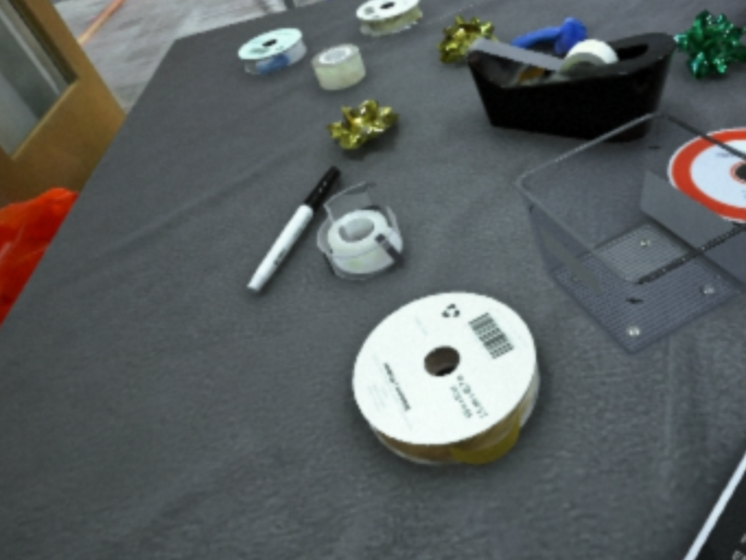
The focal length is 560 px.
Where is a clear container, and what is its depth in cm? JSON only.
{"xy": [657, 239], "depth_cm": 35.2}
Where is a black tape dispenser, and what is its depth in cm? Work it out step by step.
Pixel: (565, 108)
Endpoints: (477, 88), (664, 85)
Apparent span = √((664 − 477)² + (88 − 85)²) = 187 px
Actual span ≈ 14.6 cm
Distance = focal length × actual span / apparent span = 560 × 14.6 / 187 = 43.7 cm
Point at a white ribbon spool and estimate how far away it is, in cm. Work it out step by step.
Pixel: (458, 337)
Endpoints: (352, 379), (539, 379)
Apparent span = 539 − 352 = 187 px
Actual span ≈ 10.1 cm
Distance = focal length × actual span / apparent span = 560 × 10.1 / 187 = 30.2 cm
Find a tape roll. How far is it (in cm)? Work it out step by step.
Pixel: (370, 243)
Endpoints: (321, 252), (393, 216)
Apparent span = √((393 − 321)² + (252 − 216)²) = 80 px
Actual span ≈ 5.9 cm
Distance = focal length × actual span / apparent span = 560 × 5.9 / 80 = 41.3 cm
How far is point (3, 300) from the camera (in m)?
1.137
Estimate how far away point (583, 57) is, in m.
0.416
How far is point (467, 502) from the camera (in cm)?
26.5
